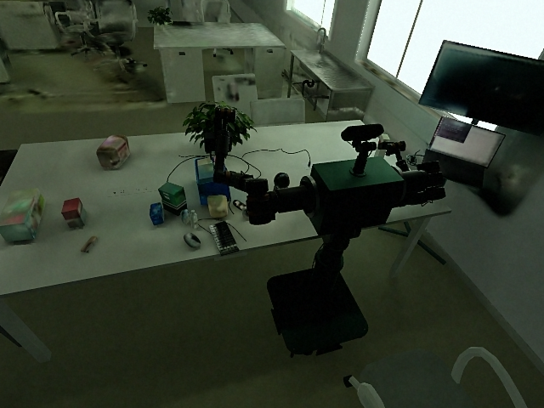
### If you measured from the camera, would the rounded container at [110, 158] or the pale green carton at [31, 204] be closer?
The pale green carton

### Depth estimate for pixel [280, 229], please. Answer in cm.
~166 centimeters

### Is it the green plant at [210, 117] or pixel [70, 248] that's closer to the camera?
Pixel [70, 248]

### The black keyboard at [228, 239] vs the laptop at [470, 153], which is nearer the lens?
The black keyboard

